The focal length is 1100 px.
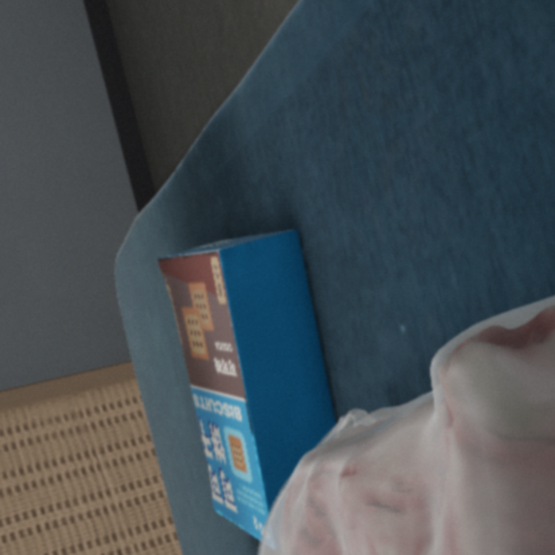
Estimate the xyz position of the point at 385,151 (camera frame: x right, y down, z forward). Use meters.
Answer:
(0.044, -0.051, 0.449)

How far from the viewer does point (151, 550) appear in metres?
1.482

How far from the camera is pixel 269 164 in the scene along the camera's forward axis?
0.590 m

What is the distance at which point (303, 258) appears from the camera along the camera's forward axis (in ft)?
1.861

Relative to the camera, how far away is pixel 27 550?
4.802 feet

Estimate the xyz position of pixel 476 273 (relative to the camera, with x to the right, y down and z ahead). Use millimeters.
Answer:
(72, -1, 395)

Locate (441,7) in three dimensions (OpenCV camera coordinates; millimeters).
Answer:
(57, -93, 381)

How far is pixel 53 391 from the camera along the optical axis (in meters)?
1.618

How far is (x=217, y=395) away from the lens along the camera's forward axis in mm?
615

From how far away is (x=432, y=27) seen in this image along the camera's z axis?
0.391 meters

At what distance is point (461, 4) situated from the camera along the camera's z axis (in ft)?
1.208

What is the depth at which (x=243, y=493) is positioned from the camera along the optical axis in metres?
0.603
